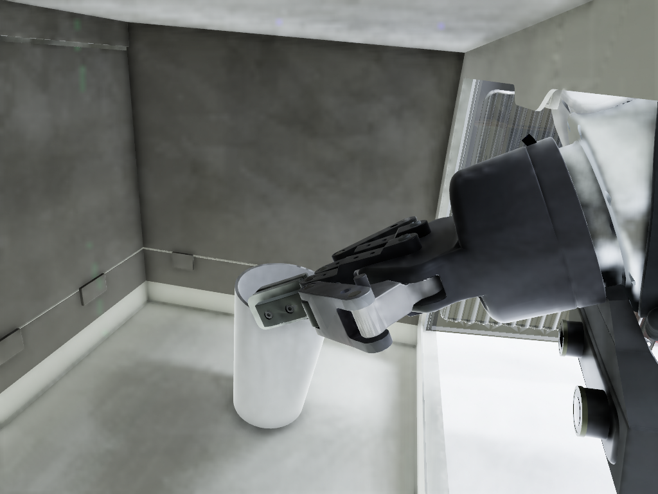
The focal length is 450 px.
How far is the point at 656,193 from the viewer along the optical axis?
146mm

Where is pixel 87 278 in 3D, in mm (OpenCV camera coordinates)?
(-197, 25, 369)

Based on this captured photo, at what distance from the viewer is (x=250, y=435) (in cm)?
31.4

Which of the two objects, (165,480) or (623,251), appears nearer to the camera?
(623,251)

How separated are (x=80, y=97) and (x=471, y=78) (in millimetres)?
277

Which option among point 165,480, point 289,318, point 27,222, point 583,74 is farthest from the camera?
point 27,222

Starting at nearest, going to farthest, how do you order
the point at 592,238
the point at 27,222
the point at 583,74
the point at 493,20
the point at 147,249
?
the point at 583,74
the point at 493,20
the point at 592,238
the point at 27,222
the point at 147,249

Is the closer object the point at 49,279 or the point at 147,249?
the point at 49,279

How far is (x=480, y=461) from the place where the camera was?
0.318 meters

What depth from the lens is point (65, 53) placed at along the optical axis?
314 millimetres

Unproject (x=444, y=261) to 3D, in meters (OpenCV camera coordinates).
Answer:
(0.047, 0.006, 0.184)

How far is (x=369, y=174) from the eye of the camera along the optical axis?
1.254 ft

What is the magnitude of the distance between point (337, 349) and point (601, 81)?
1.173 feet

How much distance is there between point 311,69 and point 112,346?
28.8cm

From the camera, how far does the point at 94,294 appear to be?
37.8cm

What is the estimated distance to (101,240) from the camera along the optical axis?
38.1 centimetres

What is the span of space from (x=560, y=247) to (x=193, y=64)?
32.5 cm

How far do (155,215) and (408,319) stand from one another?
0.851 feet

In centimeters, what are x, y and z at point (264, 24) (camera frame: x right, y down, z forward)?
(-3.6, -12.4, 25.2)

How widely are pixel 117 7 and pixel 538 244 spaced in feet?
0.755

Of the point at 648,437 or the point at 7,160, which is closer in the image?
the point at 648,437

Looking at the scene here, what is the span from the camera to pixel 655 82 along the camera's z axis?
0.220 ft

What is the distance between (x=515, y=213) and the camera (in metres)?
0.173
